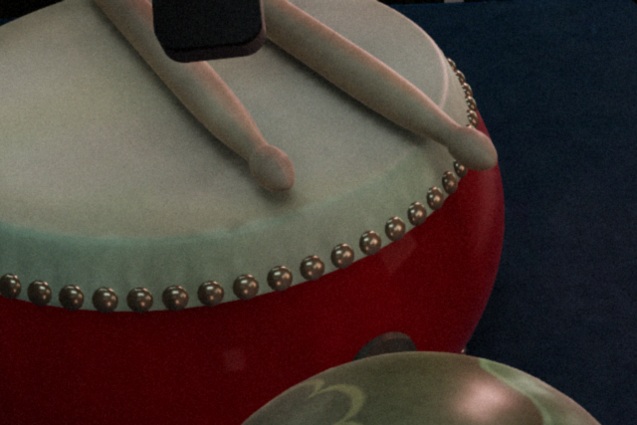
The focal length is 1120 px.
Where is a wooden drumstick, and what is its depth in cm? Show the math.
Position in the image: (195, 89)
Edges: (182, 103), (216, 72)
Apparent size = sqrt((216 - 182)**2 + (103 - 72)**2) = 46 px
Actual size ~ 1.6 cm
Distance = focal length * actual size / apparent size = 1120 * 1.6 / 46 = 39.0 cm
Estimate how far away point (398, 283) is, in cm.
38.5
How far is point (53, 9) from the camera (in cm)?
47.8
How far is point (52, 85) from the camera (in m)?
0.427
